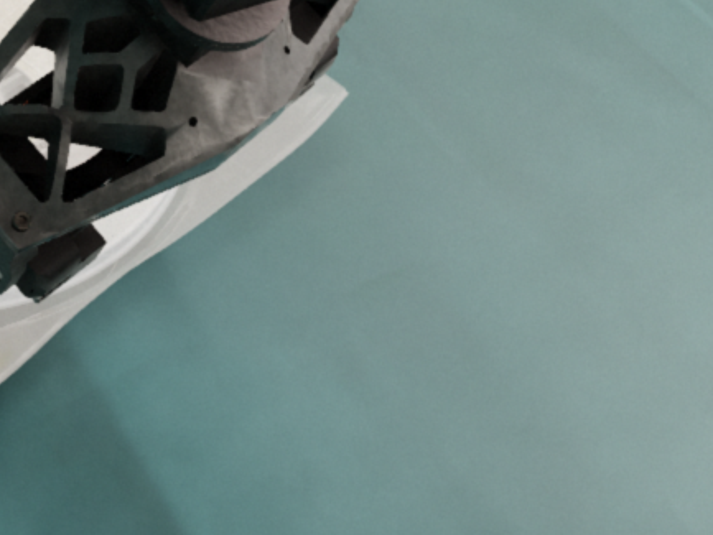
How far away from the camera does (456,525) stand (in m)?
0.42

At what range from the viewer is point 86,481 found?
41.3 centimetres

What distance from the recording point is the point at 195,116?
34.6 centimetres

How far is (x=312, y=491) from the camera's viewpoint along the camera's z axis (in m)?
0.42

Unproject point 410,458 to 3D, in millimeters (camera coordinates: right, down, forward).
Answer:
(17, 63, 437)

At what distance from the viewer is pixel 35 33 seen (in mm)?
346

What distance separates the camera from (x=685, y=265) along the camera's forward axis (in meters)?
0.50

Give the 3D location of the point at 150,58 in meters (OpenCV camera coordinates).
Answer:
(-0.055, -0.056, 0.340)

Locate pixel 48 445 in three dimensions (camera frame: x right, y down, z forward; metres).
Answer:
(-0.101, 0.058, 0.419)

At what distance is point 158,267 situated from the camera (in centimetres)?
46.7

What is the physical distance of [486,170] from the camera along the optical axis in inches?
20.38

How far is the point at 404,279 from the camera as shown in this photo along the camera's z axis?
480 millimetres
